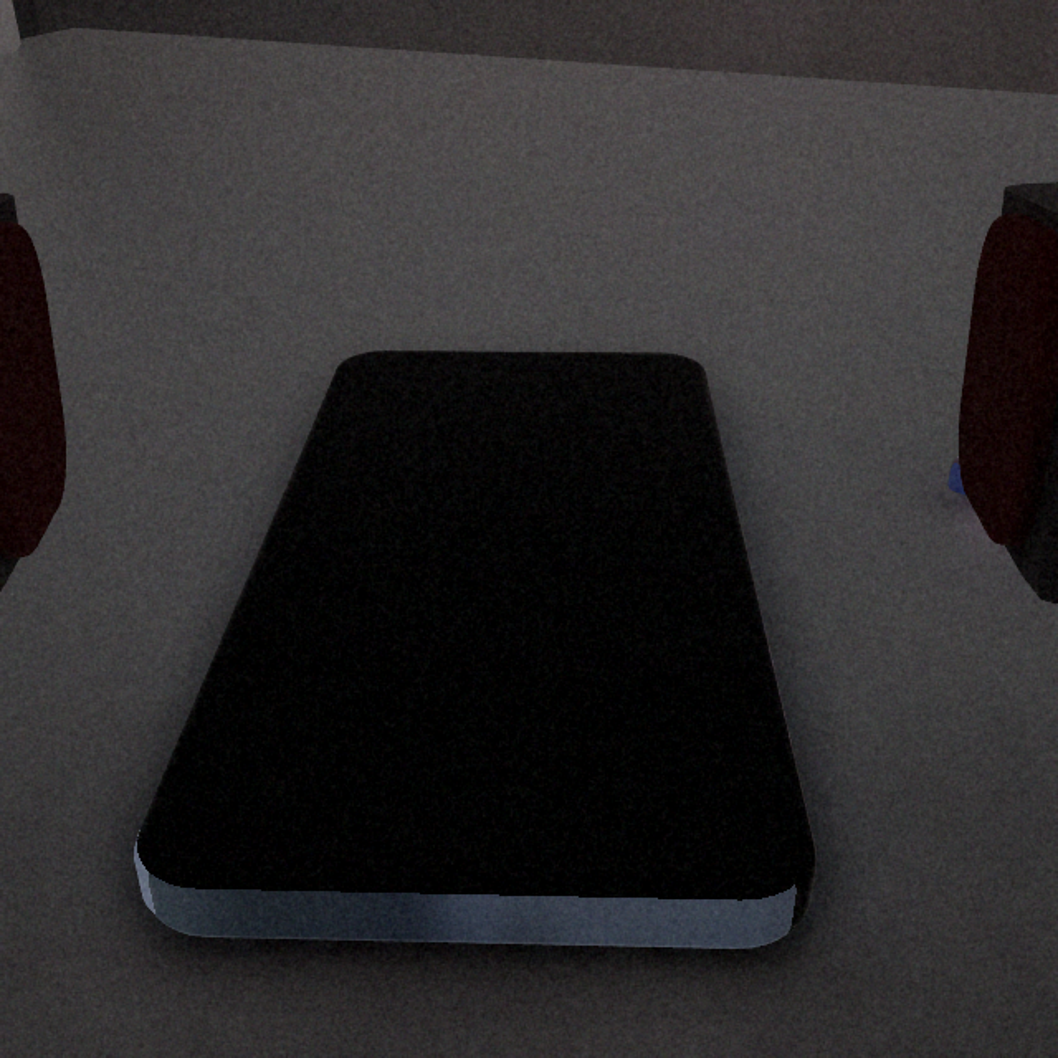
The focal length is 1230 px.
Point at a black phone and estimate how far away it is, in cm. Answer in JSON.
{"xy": [511, 615], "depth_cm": 18.5}
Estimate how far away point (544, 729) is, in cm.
16.2
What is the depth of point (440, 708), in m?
0.166
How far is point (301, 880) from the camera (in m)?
0.140
